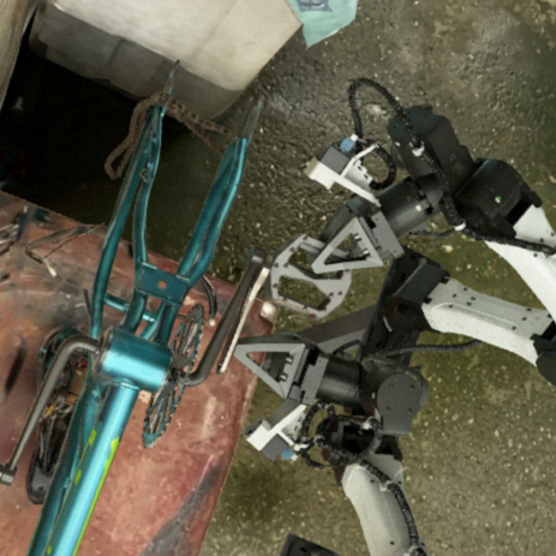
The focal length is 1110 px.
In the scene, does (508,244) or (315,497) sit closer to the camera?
(508,244)

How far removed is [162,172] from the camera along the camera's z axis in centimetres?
256.3

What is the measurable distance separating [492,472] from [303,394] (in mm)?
1532

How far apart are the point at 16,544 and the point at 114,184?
106.7cm

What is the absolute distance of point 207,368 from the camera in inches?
50.12

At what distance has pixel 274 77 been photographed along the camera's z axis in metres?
2.685

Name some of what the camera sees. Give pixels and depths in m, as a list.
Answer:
- bike chain (184,113): 1.462 m

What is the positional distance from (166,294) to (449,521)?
1.551 m

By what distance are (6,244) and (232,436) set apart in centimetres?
46.0

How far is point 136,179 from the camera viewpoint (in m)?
1.470

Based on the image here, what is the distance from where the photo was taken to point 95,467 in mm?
1234

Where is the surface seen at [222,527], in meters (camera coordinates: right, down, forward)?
(-0.122, 0.552, 2.476)

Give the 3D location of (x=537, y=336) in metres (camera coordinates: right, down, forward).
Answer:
(0.321, 0.073, 1.371)

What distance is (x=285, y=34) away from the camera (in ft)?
6.315

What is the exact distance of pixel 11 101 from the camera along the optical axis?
8.142ft

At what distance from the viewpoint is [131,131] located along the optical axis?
1.564 metres

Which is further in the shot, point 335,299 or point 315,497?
point 315,497

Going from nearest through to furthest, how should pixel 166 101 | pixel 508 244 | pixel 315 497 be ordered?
pixel 508 244
pixel 166 101
pixel 315 497
